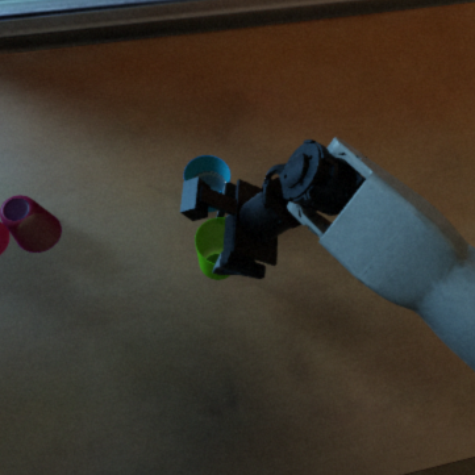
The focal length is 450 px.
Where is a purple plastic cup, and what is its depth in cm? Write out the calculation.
Location: (20, 221)
Edges: (6, 200), (52, 246)
Size in the image = √((52 - 6)² + (246 - 200)²) = 65 px
True size ≈ 10.2 cm
Depth = focal length × true size / size in the image = 450 × 10.2 / 65 = 70.6 cm
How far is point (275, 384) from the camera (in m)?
0.724
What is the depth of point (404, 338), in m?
0.763
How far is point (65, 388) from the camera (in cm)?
70.0
